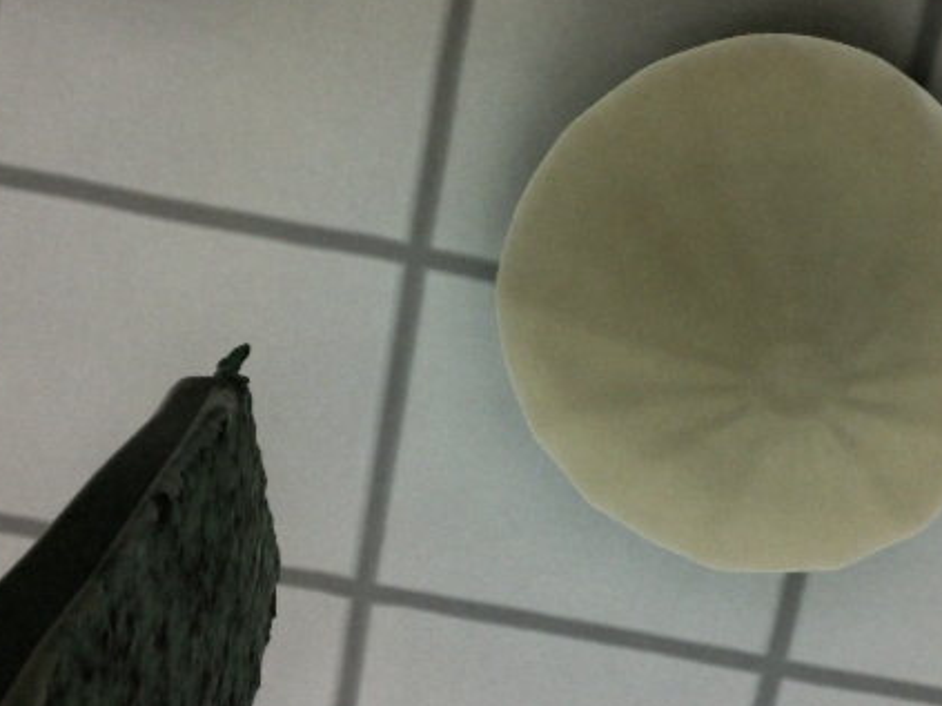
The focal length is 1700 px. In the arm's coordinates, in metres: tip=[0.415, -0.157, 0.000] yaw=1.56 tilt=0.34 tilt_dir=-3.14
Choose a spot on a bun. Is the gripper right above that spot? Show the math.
Bun: at (751, 270)
Where the gripper would land: (759, 404)
Offset right in the picture ≈ -0.001 m
Offset up in the picture ≈ 0.011 m
Picture right, in the arm's axes = (cos(yaw), sin(yaw)) = (cos(1.56), sin(1.56)) = (0.011, 1.000)
Picture up, in the arm's axes = (-sin(yaw), cos(yaw)) = (-1.000, 0.011)
Move = offset right * picture right + offset up * picture up = -0.001 * (0.011, 1.000) + 0.011 * (-1.000, 0.011) = (-0.011, -0.001) m
New position = tip + move = (0.415, -0.157) + (-0.011, -0.001) = (0.404, -0.158) m
Distance to move = sqrt((-0.011)^2 + (-0.001)^2) = 0.011 m
Lined up (within 0.02 m)? 0.011 < 0.02, so yes
